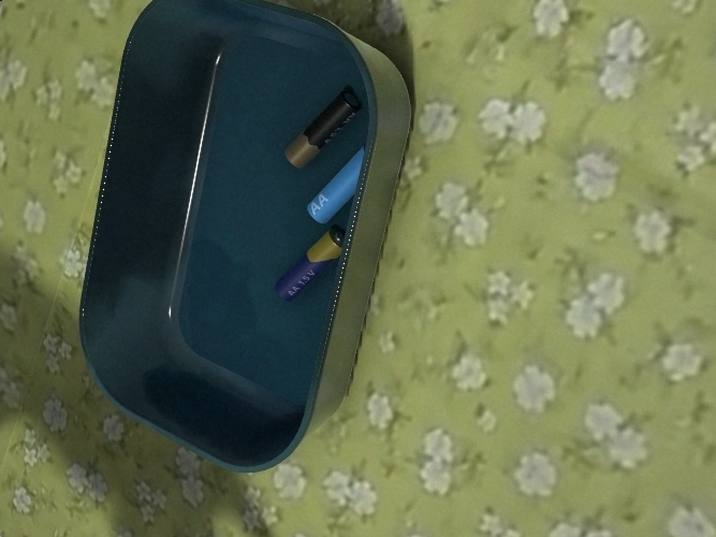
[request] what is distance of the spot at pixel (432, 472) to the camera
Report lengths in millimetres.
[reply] 642 mm
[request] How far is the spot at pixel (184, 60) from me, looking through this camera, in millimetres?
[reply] 674 mm
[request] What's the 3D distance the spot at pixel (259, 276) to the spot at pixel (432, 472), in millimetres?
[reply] 148 mm
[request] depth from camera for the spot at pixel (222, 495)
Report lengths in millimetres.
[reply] 726 mm
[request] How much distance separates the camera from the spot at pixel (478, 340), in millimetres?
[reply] 618 mm
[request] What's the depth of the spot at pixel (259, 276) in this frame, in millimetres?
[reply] 689 mm
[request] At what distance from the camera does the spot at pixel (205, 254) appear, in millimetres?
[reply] 709 mm
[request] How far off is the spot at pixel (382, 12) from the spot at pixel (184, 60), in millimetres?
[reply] 121 mm
